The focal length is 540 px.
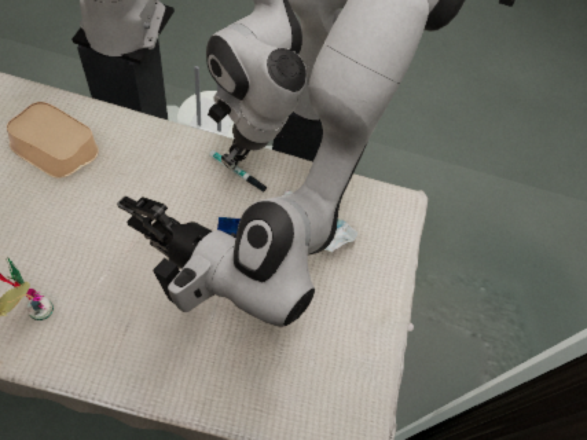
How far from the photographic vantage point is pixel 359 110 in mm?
661

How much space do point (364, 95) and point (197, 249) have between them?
1.091 feet

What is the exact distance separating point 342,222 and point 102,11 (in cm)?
70.1

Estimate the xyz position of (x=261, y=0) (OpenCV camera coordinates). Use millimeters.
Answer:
(-53, -370, 911)

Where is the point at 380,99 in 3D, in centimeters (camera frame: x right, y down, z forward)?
(10.7, -14.8, 66.1)

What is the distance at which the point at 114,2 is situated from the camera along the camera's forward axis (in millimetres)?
1182

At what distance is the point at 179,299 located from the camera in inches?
30.60

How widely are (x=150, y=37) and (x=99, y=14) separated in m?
0.14

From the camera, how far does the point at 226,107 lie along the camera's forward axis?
97.0 centimetres

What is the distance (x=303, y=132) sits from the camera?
131.9 centimetres

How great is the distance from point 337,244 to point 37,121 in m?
0.66

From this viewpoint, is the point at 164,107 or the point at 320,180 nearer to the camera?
the point at 320,180

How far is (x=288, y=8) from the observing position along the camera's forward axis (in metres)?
0.91

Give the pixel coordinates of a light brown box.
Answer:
[43, 140]

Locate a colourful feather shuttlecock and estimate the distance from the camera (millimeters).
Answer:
(40, 304), 960 millimeters

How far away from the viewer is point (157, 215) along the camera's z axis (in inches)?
31.79

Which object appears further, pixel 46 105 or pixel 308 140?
pixel 308 140

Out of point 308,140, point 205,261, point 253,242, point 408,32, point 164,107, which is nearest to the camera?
point 408,32

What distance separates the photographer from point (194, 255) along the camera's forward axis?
31.26 inches
